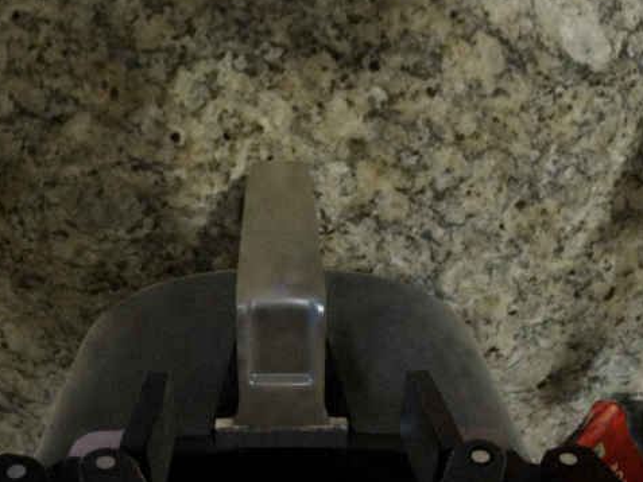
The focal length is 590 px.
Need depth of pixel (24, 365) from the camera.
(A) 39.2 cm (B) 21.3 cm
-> A
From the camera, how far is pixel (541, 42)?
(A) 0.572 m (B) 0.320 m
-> B
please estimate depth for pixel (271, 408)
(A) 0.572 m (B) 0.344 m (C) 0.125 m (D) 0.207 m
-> D
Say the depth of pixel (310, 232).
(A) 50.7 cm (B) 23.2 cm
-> B
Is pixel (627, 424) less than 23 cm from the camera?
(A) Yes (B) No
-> B
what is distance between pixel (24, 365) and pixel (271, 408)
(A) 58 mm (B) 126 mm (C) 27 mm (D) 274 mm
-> D
